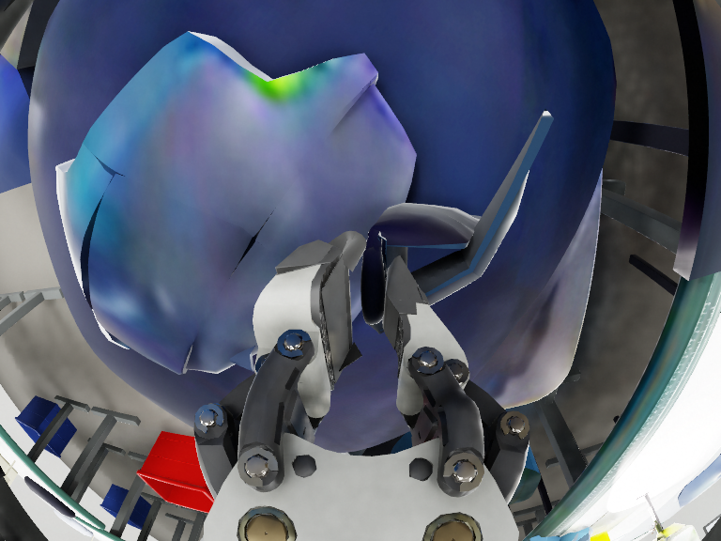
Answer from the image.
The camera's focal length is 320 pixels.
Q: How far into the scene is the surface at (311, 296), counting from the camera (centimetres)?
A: 8.6 centimetres
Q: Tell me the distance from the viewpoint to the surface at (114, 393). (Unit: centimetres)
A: 131.3 centimetres
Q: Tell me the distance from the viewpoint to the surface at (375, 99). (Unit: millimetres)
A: 169 millimetres
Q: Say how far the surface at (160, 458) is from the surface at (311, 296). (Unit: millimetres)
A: 1833 millimetres
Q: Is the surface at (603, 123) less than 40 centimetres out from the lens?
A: yes
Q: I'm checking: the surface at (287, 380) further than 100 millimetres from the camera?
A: no
